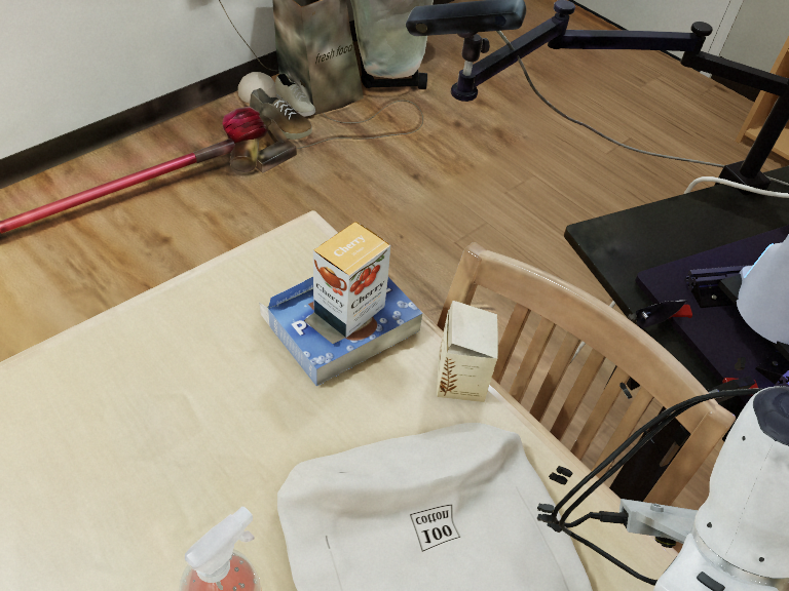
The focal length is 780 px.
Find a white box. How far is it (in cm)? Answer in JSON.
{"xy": [342, 273], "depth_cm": 105.4}
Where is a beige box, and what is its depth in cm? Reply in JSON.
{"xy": [468, 373], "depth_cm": 109.5}
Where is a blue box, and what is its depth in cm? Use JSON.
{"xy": [298, 298], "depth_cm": 119.1}
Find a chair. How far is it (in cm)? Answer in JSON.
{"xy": [667, 379], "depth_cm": 109.2}
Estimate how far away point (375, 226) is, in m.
2.450
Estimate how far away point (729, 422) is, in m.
1.038
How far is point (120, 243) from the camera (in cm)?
231.6
